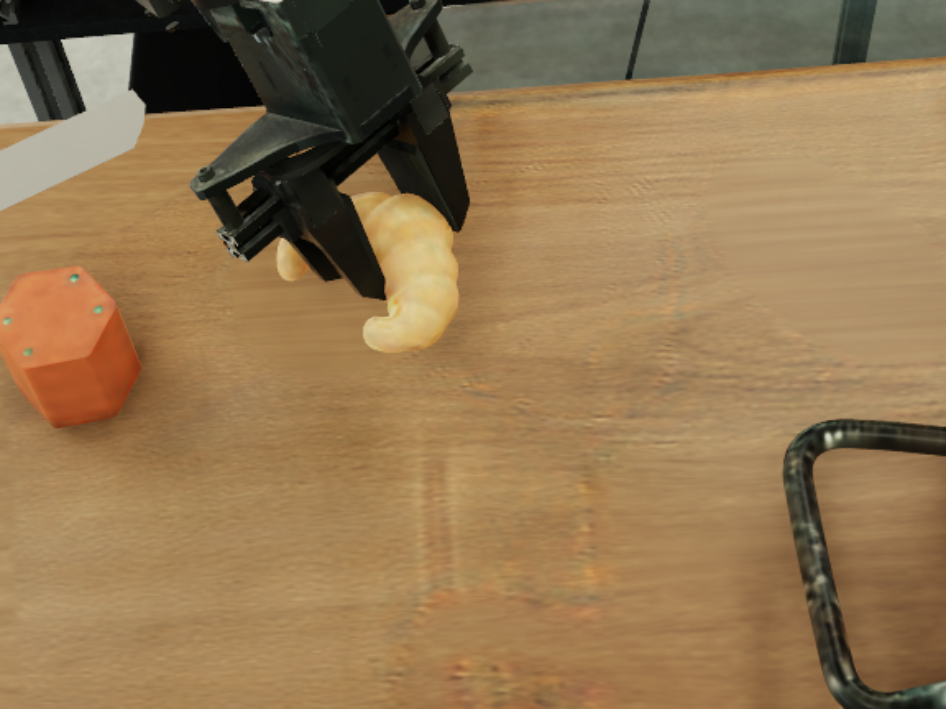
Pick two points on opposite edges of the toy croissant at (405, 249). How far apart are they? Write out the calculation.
True span ≈ 5.3 cm
Endpoints: (401, 193), (414, 351)
Apparent span = √((414 − 401)² + (351 − 193)²) = 159 px
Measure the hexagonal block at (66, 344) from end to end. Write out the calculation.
True span ≈ 5.7 cm
Endpoints: (30, 272), (104, 419)
Apparent span = √((104 − 30)² + (419 − 272)²) = 165 px
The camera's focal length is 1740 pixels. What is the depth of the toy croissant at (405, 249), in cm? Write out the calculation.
Distance = focal length × true span / apparent span = 1740 × 5.3 / 159 = 58.0 cm
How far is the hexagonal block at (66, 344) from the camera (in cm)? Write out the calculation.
Distance = focal length × true span / apparent span = 1740 × 5.7 / 165 = 60.1 cm
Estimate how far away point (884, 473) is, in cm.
57.1
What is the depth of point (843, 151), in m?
0.645
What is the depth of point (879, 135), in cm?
64.8
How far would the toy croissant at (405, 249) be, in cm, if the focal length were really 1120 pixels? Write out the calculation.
Distance = focal length × true span / apparent span = 1120 × 5.3 / 159 = 37.3 cm
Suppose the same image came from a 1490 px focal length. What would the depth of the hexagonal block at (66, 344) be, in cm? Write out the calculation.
Distance = focal length × true span / apparent span = 1490 × 5.7 / 165 = 51.5 cm
